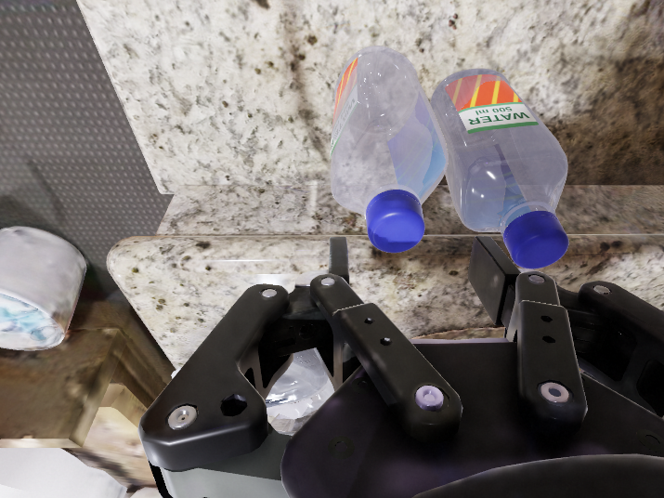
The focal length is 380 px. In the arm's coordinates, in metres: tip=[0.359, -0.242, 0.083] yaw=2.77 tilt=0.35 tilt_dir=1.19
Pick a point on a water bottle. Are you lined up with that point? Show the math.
Water bottle: at (374, 114)
Where the gripper would land: (400, 218)
Error right in the image ≈ -0.010 m
Error up in the image ≈ 0.024 m
Image right, in the arm's axes = (cos(yaw), sin(yaw)) = (cos(2.77), sin(2.77)) = (-0.932, 0.363)
Image up, in the arm's axes = (-sin(yaw), cos(yaw)) = (-0.363, -0.932)
Move = error right × image right + error up × image up = -0.010 × (-0.932, 0.363) + 0.024 × (-0.363, -0.932) = (0.001, -0.026) m
New position = tip + move = (0.359, -0.242) + (0.001, -0.026) = (0.360, -0.268) m
Distance to move = √(0.001² + (-0.026)²) = 0.026 m
Lined up (within 0.02 m)? 0.026 ≥ 0.02, so no
